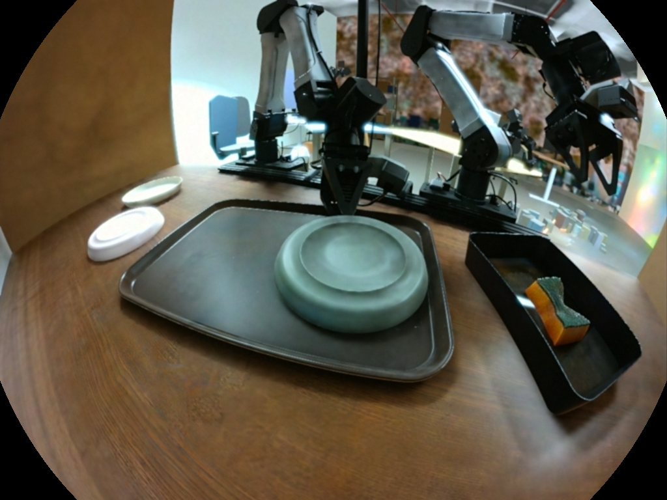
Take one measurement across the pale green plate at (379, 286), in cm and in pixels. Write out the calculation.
Actual size ≈ 16.7 cm
Edges: (273, 274), (427, 274)
Size in the image = 427 - 273 = 154 px
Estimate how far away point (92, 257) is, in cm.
29.3
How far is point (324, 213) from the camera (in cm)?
42.7
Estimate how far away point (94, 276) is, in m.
0.26
